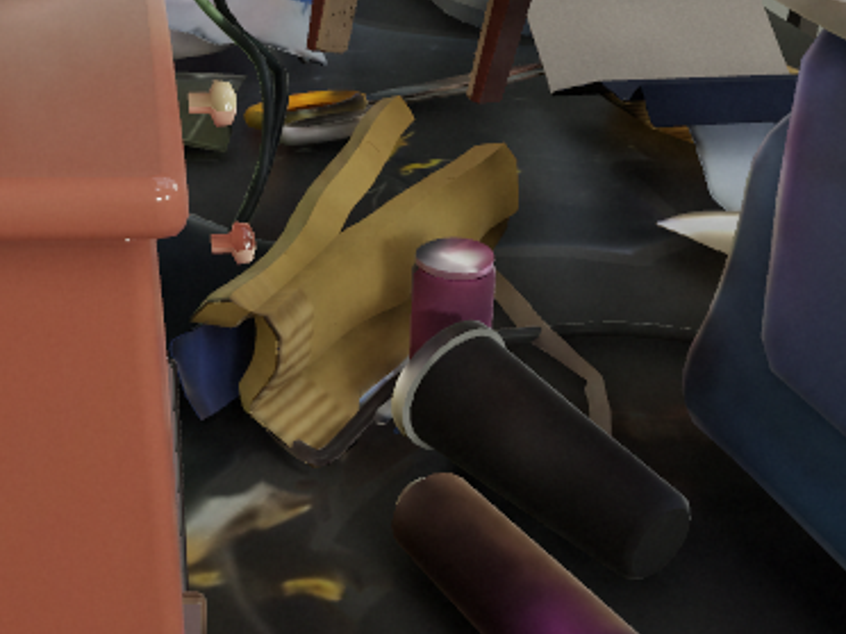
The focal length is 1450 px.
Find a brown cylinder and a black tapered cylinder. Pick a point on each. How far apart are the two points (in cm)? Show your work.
Brown cylinder: at (501, 566), depth ~ 39.5 cm
Black tapered cylinder: at (453, 378), depth ~ 46.5 cm
Gap across the image ~ 6.2 cm
Depth gap = 46.5 - 39.5 = 7.0 cm
Straight-line distance = sqrt(gap across the image**2 + depth gap**2) = sqrt(6.2**2 + 7.0**2) = 9.4 cm
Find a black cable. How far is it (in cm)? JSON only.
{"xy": [264, 69], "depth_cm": 60.0}
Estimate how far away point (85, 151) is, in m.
0.181
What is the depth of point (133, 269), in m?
0.185
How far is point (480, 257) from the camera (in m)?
0.503
